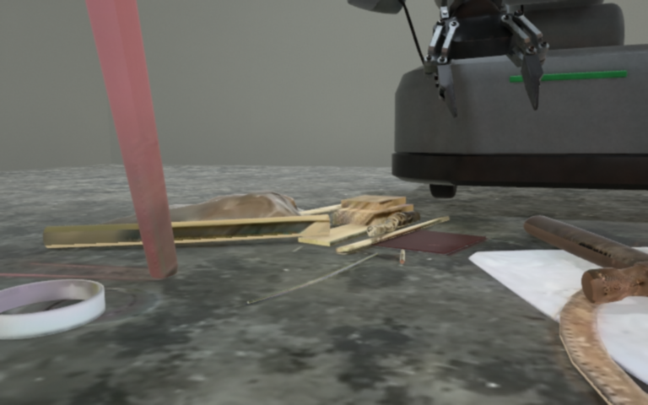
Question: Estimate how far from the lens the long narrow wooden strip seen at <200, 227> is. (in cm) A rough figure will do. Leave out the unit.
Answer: 59

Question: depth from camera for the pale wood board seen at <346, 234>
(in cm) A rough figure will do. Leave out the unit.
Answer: 63

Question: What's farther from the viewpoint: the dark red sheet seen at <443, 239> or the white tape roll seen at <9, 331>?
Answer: dark red sheet

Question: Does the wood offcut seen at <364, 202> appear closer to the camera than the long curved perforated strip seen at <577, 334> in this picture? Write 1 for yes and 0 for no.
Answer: 0

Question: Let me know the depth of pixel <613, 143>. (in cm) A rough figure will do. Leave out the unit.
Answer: 73

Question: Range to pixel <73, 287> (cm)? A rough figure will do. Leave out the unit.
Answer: 40

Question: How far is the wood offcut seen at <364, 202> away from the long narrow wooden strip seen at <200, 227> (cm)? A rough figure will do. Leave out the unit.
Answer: 25

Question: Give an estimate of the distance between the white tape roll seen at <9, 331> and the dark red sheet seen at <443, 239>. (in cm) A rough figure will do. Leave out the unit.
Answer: 46

